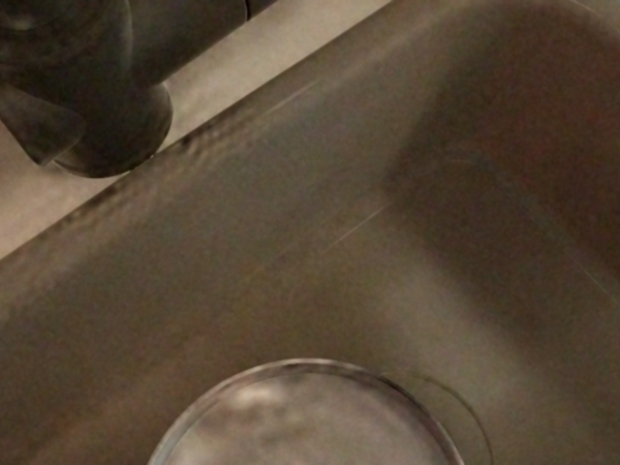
1. What's the range from the camera to the spot at (x=384, y=387)? I need it in cm.
17.9
2. Which one's nearer, the spot at (x=279, y=67) or the spot at (x=145, y=2)?
spot at (x=145, y=2)
3. Let me know the depth of the spot at (x=239, y=449). I need it in cm.
17.9
